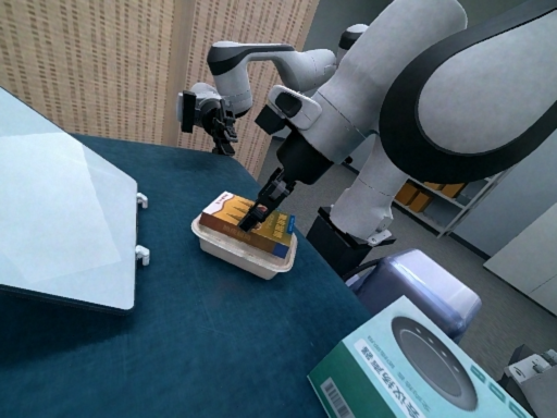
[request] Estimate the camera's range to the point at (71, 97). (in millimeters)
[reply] 740 millimetres
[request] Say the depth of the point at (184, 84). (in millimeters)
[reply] 917 millimetres
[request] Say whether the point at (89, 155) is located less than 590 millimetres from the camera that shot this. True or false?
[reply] True
